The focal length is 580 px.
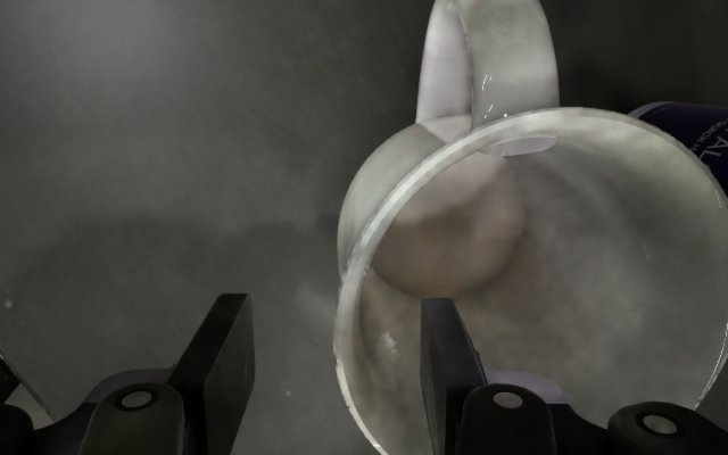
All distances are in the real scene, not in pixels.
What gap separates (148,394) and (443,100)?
0.123 metres

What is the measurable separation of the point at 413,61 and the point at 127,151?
0.102 meters

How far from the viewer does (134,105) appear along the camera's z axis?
0.632 ft

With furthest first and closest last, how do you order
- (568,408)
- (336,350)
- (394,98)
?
(394,98) → (336,350) → (568,408)

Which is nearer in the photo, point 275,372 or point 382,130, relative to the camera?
point 382,130

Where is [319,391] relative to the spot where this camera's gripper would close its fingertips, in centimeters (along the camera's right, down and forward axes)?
(-1.2, 4.2, 10.4)

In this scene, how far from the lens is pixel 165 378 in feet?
0.313

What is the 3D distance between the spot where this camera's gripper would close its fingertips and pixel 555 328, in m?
0.085

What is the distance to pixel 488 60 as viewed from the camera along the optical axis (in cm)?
12.0

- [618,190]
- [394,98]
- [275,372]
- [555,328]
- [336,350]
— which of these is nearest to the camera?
[336,350]

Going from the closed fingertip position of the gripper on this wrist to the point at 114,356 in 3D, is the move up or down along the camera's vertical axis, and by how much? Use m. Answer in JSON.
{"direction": "down", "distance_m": 0.024}

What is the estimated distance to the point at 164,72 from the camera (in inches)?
7.52

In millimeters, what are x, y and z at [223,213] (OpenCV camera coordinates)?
(-50, -5, 207)

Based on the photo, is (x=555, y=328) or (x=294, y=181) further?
(x=294, y=181)

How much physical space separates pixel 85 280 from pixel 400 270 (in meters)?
0.112

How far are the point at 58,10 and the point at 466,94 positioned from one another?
5.11 inches

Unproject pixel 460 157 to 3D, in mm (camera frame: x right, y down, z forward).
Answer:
(19, -14, 114)

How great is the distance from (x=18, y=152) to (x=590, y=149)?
0.579 feet

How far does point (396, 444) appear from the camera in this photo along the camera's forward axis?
13.1 centimetres

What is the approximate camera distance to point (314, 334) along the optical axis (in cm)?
22.5

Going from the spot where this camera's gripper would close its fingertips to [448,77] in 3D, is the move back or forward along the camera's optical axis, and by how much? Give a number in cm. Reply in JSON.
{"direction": "forward", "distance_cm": 3.9}

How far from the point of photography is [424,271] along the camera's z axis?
0.211m

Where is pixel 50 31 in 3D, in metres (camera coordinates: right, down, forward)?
(-0.099, -0.062, 0.183)

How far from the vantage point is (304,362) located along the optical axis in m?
0.228

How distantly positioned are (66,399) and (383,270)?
0.424 ft

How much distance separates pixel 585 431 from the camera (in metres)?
0.082

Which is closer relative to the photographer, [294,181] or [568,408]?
[568,408]
